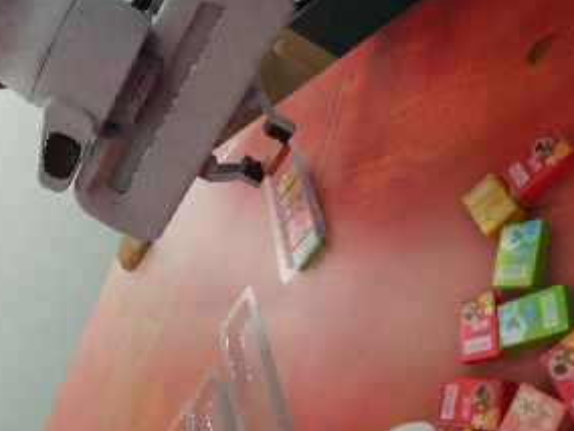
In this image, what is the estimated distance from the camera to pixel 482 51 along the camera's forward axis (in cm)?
30.4

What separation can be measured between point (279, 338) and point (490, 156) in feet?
0.534

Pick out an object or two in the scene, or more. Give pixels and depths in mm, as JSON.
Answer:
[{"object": "pink box", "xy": [546, 429], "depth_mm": 183}, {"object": "clear plastic tray", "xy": [285, 264], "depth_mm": 359}]

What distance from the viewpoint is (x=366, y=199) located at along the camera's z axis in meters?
0.336

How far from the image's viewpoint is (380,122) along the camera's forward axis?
1.185ft

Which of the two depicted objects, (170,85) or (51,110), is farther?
(170,85)

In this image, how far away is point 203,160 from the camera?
0.378m

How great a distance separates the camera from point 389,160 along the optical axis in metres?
0.334

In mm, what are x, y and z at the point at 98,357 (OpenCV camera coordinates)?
(-256, 192, 737)

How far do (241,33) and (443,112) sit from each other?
0.423ft

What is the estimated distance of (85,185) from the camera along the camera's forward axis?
359mm

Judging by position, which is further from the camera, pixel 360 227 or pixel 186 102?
pixel 186 102

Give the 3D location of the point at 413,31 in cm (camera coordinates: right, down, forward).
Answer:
(8.1, -12.0, 37.7)

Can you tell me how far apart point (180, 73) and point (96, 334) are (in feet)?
1.886

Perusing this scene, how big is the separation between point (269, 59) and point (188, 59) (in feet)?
1.856

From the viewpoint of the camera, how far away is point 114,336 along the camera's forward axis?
2.325 ft

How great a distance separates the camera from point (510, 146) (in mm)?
257

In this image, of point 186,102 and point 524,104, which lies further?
point 186,102
